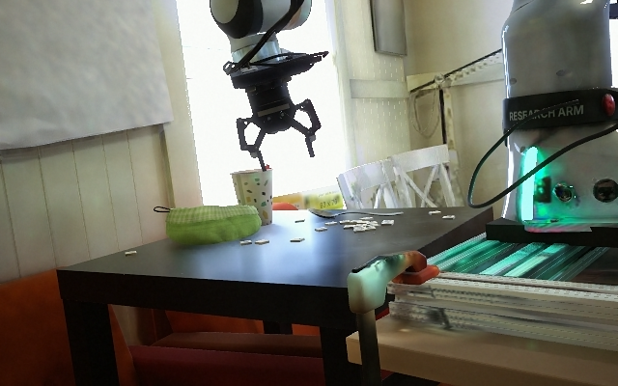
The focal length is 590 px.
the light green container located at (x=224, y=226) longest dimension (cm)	17.0
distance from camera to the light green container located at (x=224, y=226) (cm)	102.3
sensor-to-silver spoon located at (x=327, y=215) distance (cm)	118.9
